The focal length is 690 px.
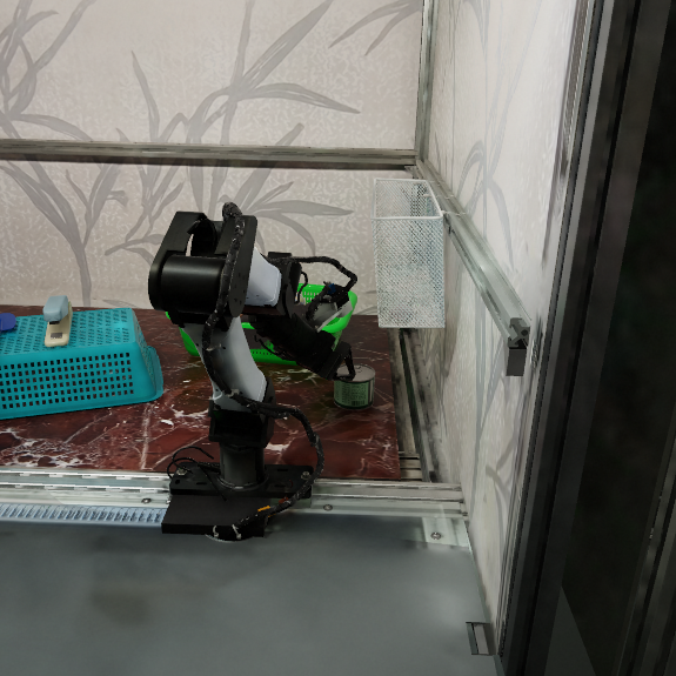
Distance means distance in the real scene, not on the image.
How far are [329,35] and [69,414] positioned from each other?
3.124 ft

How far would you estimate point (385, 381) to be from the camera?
135.5 centimetres

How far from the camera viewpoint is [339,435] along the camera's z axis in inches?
45.75

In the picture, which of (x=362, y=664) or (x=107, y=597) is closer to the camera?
(x=362, y=664)

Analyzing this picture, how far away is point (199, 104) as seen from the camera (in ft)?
5.118

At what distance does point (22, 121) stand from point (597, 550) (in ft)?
4.852

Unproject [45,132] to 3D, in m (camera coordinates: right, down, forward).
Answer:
(-0.673, -0.473, 1.589)

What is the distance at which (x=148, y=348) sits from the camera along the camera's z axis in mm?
1467

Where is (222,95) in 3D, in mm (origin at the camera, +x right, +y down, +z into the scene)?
(-258, -542, 1552)

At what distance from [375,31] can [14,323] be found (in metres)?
0.953

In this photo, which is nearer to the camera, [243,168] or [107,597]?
[107,597]

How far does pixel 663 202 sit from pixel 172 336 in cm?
111.1

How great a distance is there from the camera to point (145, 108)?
5.137ft

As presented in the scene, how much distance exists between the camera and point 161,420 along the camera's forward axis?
3.922 feet

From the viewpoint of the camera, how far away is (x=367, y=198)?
5.351 ft

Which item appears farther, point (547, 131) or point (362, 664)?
point (362, 664)

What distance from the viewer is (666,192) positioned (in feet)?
2.186
